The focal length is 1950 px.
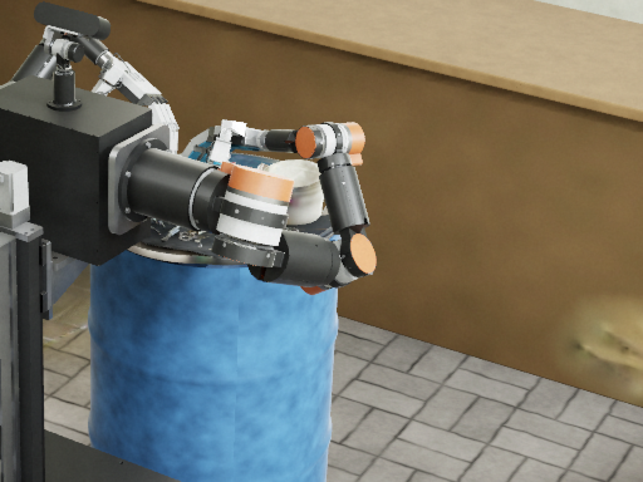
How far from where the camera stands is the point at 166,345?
4.338 meters

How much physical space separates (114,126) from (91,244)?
0.243 metres

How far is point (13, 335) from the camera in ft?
12.675

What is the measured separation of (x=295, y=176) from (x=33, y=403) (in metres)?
0.911

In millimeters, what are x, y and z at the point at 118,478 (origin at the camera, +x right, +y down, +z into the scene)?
(-457, 536, 4387)

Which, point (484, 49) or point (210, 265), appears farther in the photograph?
point (484, 49)

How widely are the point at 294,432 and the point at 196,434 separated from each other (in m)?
0.240

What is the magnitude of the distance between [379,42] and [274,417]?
1435 mm

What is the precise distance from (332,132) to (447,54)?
1534 millimetres

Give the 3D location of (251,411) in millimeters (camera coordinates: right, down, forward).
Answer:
(-158, 386, 4416)

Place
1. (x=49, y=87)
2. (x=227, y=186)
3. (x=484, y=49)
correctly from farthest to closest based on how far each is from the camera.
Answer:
1. (x=484, y=49)
2. (x=49, y=87)
3. (x=227, y=186)

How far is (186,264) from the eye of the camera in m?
4.246

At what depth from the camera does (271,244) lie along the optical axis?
12.128ft

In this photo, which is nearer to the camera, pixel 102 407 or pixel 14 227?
pixel 14 227

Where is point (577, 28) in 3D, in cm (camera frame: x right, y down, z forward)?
(74.4, -62.0, 566.8)

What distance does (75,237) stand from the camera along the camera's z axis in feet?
12.678

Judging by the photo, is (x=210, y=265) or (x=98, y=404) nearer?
(x=210, y=265)

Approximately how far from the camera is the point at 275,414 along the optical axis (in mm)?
4453

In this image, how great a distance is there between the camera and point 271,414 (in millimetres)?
4446

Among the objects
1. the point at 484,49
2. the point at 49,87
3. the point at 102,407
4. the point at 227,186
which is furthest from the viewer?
the point at 484,49

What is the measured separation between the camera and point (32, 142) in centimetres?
383.2

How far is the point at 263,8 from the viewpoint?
568.9cm

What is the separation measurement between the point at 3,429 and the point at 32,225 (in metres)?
0.434
